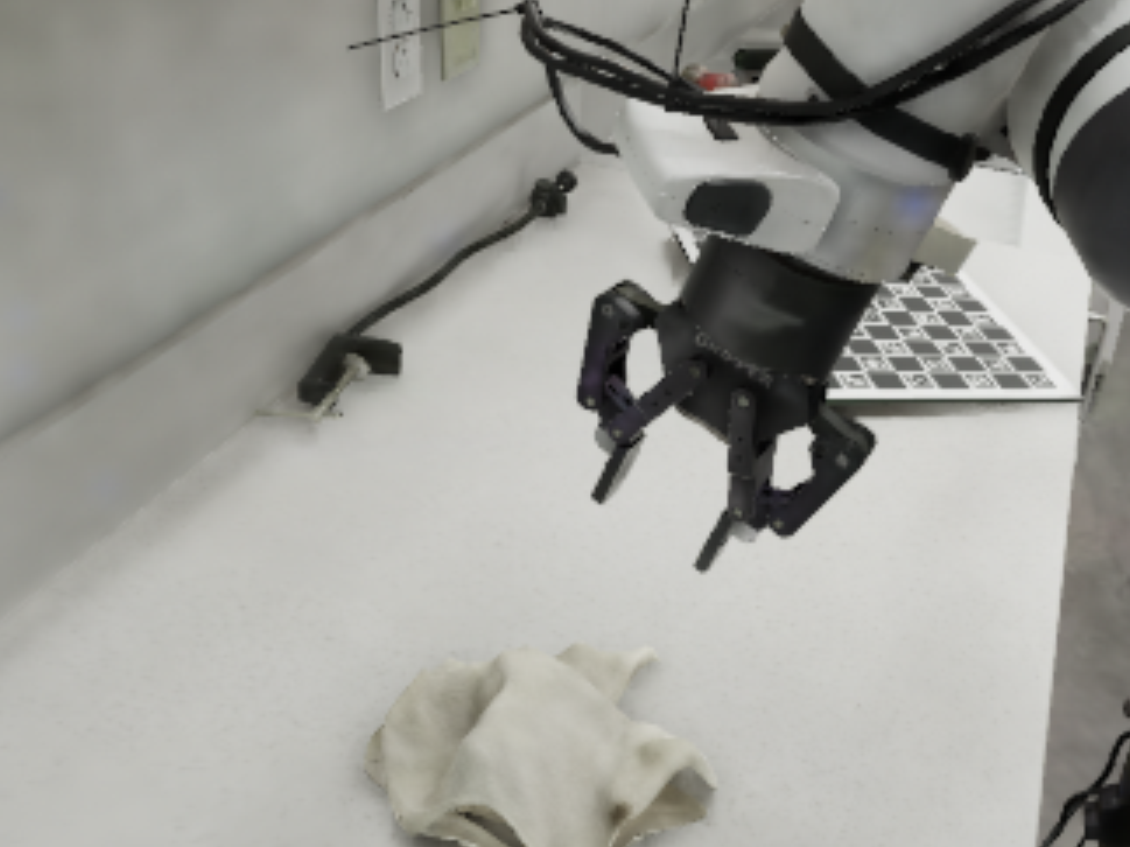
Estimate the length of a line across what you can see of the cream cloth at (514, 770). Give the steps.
Real span ≈ 13.2 cm
Edges: (402, 827), (625, 715)
Apparent span = √((625 − 402)² + (827 − 715)²) = 250 px
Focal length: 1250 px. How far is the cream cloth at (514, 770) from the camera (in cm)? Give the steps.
Depth = focal length × real span ÷ apparent span = 1250 × 13.2 ÷ 250 = 66.0 cm
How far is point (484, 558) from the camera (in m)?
0.847
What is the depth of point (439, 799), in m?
0.648
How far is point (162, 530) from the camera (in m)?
0.842
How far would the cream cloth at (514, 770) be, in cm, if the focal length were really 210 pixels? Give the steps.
Depth = focal length × real span ÷ apparent span = 210 × 13.2 ÷ 250 = 11.1 cm
